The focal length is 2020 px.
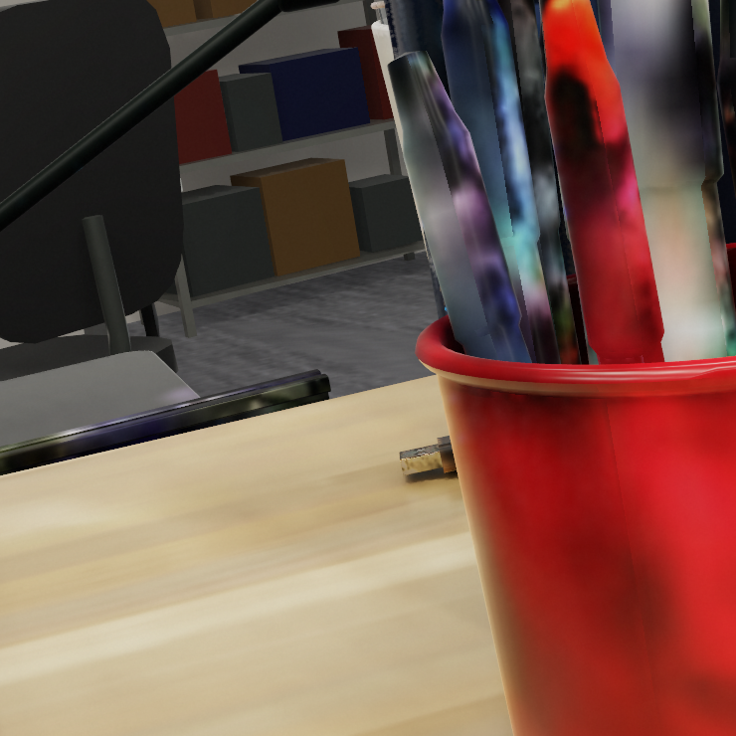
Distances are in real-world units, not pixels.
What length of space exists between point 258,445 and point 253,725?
22.7 centimetres

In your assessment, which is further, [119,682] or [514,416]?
[119,682]

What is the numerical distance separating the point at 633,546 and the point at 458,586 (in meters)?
0.171

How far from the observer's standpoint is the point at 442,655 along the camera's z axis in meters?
0.409

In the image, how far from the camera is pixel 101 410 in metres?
1.310

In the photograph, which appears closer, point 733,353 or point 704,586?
point 704,586

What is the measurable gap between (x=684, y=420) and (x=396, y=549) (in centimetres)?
21.9

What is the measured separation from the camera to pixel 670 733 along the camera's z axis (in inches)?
11.31

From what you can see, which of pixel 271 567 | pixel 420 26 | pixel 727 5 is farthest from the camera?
pixel 271 567

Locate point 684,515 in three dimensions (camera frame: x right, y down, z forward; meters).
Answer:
(0.043, 0.020, 0.276)

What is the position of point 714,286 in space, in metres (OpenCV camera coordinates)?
(0.057, -0.013, 0.333)

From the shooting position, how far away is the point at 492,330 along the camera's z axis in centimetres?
31.3

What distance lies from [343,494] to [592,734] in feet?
0.814

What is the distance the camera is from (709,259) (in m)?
0.332

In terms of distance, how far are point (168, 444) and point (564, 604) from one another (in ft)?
1.160

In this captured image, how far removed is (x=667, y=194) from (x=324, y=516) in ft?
0.699

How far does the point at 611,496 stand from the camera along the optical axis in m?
0.281

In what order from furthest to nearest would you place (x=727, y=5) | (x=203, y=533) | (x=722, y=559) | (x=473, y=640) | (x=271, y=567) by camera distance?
1. (x=203, y=533)
2. (x=271, y=567)
3. (x=473, y=640)
4. (x=727, y=5)
5. (x=722, y=559)

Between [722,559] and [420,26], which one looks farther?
[420,26]

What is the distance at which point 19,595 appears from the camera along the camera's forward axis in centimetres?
50.2

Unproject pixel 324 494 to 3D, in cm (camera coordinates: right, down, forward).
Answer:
(-1.2, 3.4, 54.4)

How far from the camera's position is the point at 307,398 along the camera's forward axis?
1.134 meters

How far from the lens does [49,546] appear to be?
54.1cm
